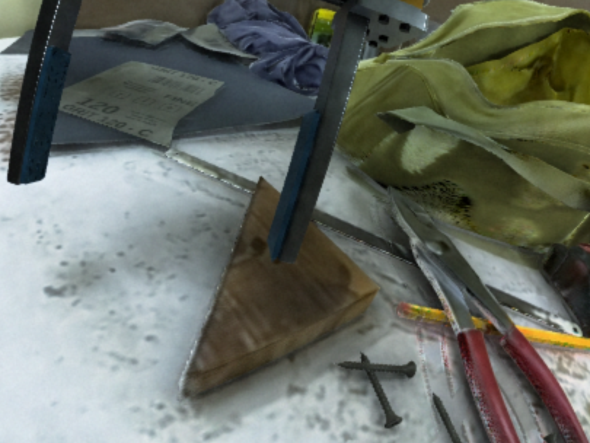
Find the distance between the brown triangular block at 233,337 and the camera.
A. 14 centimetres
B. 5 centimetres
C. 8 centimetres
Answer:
A
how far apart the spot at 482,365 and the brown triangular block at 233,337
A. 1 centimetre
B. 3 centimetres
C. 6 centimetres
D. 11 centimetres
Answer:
D
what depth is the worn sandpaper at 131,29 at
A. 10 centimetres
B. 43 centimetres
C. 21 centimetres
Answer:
B
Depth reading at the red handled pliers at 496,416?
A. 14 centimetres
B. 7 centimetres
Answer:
A
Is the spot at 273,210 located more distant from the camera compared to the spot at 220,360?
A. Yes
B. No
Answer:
A
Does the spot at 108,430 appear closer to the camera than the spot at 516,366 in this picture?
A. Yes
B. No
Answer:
A
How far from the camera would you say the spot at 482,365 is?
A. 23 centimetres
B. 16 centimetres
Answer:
B
